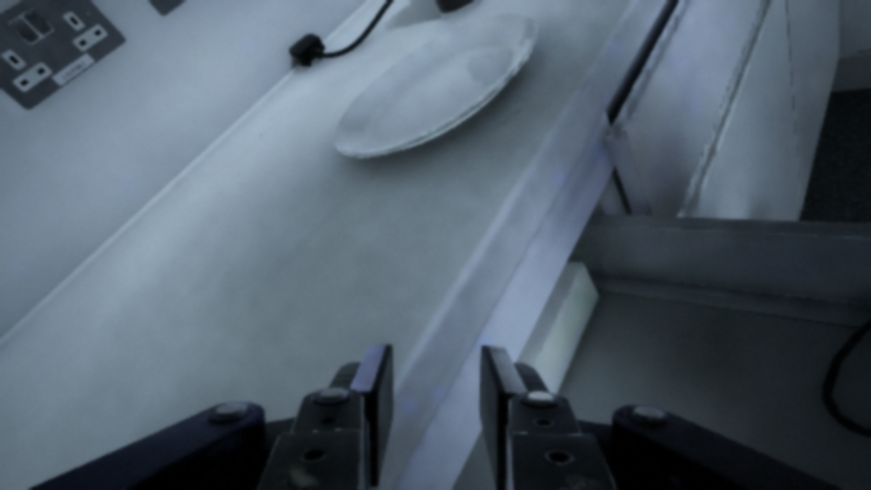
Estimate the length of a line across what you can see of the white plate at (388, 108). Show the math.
Actual size: about 18.4 cm
Edges: (340, 151), (533, 22)
Size in pixels = sqrt((533 - 340)^2 + (151 - 22)^2) = 232 px
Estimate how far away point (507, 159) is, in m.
0.303
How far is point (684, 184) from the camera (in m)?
0.488
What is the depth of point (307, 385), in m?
0.250
